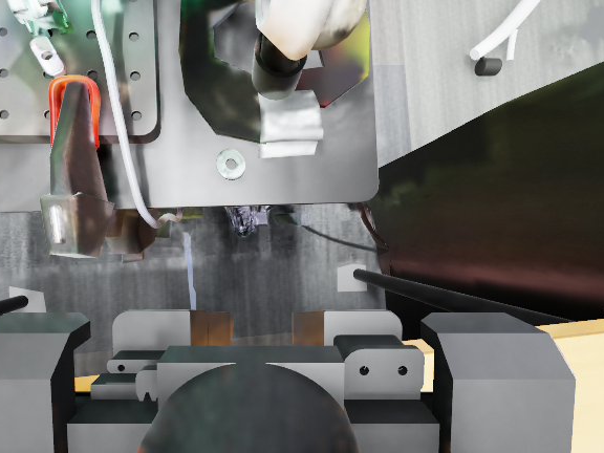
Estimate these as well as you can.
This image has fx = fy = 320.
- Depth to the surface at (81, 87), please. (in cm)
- Somewhere near 17.0 centimeters.
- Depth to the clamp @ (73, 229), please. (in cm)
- Somewhere near 15.0 centimeters.
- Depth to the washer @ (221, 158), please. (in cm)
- Somewhere near 21.1 centimeters.
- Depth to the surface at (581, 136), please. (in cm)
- Somewhere near 45.9 centimeters.
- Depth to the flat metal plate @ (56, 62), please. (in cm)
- Somewhere near 17.7 centimeters.
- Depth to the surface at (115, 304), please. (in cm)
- Somewhere near 94.7 centimeters.
